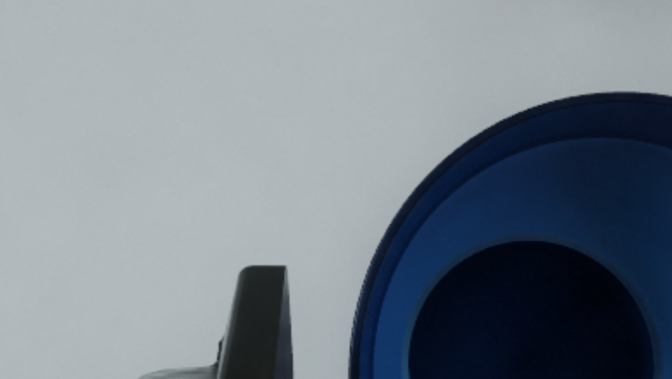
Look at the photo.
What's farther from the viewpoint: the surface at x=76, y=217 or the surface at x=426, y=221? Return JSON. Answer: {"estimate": "surface at x=76, y=217"}
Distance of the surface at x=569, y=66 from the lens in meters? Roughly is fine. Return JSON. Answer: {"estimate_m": 0.23}
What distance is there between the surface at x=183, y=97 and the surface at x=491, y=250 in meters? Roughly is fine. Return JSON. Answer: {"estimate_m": 0.08}
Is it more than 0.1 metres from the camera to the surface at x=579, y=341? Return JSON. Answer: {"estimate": true}
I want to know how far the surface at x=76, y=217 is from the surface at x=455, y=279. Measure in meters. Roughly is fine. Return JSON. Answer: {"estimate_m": 0.08}
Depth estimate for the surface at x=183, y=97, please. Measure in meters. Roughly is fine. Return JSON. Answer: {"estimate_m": 0.23}
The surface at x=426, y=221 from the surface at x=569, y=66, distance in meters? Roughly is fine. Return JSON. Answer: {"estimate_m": 0.09}
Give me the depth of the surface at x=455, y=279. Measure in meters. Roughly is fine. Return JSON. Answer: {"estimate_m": 0.22}
